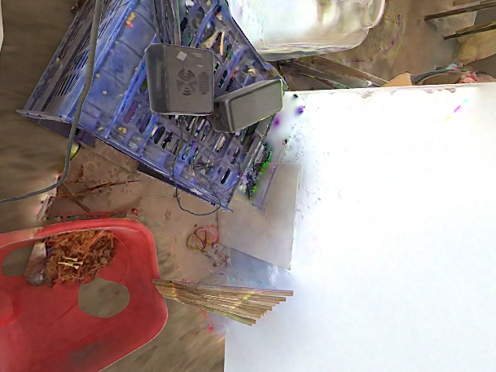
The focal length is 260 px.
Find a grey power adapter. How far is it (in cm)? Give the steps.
Pixel: (178, 92)
Opposite edges: (147, 79), (213, 79)
Size in pixels = 213 - 147 = 66 px
True size: about 8.4 cm
Depth = focal length * true size / size in pixels = 260 * 8.4 / 66 = 33.1 cm
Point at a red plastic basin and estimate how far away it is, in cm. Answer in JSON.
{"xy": [27, 331], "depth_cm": 72.1}
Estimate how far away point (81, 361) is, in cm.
78.0
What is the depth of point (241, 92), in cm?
41.7
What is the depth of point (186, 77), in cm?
33.0
